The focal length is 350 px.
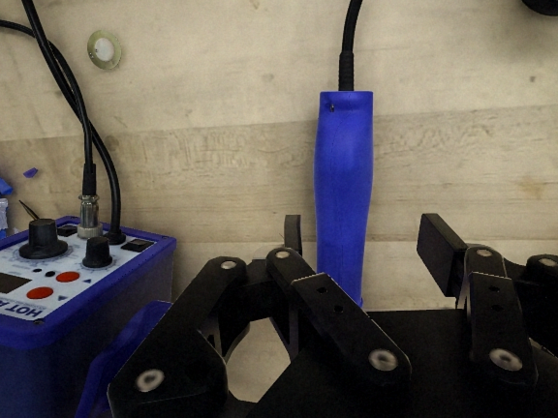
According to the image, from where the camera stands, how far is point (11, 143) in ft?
1.009

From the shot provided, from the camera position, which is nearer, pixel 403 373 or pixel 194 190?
pixel 403 373

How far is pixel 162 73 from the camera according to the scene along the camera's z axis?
265 mm

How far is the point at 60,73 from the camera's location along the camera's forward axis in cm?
26.1

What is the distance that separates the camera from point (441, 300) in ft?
0.874

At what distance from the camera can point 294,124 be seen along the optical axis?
0.835 feet

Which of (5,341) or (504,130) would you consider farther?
(504,130)

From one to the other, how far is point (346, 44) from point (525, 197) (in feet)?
0.533

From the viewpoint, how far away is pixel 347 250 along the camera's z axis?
0.229 metres

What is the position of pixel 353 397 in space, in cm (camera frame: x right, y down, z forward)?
(1.5, 3.9, 7.2)

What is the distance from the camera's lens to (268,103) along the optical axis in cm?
25.4

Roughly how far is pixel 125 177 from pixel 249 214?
0.351ft

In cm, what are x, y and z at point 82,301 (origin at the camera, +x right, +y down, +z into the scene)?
(-10.6, 5.0, 19.7)

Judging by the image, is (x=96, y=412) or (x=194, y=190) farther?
(x=194, y=190)

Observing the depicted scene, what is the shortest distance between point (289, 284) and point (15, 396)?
16.6 cm

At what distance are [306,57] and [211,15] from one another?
7.2cm

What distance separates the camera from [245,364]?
0.319 meters
